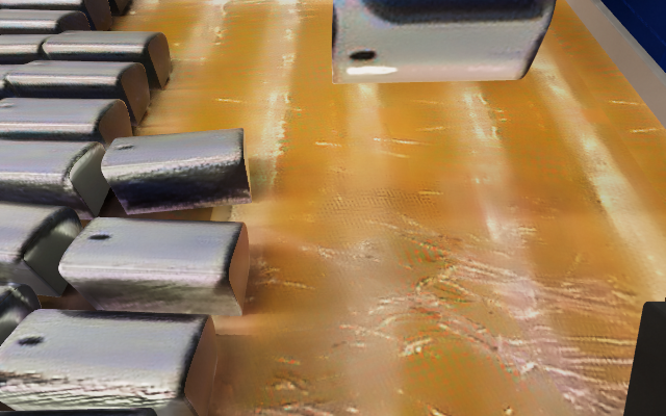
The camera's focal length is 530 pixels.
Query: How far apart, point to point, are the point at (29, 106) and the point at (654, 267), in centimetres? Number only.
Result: 31.9
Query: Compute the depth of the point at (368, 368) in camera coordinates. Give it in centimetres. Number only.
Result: 20.5
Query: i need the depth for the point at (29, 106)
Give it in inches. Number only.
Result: 11.1
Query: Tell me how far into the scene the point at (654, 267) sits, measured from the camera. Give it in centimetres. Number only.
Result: 23.9
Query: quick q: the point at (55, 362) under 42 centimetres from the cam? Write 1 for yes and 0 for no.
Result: 1
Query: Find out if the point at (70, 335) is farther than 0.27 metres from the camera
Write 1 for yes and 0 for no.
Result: 0
